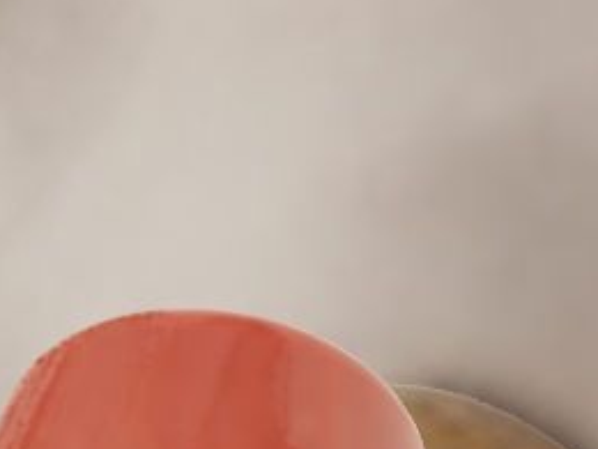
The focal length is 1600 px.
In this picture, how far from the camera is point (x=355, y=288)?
about 35.1 centimeters
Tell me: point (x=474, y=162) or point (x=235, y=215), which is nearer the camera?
point (x=474, y=162)
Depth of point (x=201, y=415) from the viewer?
about 14.8 centimeters
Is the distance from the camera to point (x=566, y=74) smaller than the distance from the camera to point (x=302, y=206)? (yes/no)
yes
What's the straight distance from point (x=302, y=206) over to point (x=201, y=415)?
about 21.7 centimeters
